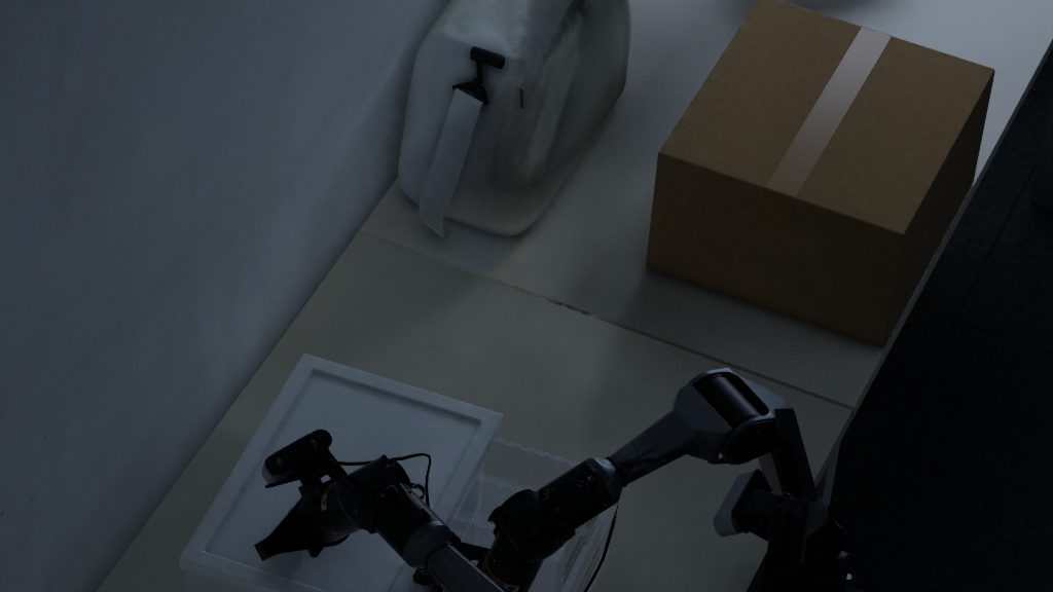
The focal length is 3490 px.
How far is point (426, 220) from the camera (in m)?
4.514
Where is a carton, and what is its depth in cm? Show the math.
Pixel: (772, 189)
Endpoints: (766, 309), (864, 26)
Size in the image = √((864 − 766)² + (309 − 26)²) = 299 px
Physical size ≈ 40.9 cm
Depth = focal length × physical size ÷ size in the image = 3490 × 40.9 ÷ 299 = 477.4 cm
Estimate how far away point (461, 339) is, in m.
4.412
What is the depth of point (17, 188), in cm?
349.6
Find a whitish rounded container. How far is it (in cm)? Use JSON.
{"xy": [498, 140], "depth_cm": 446.9}
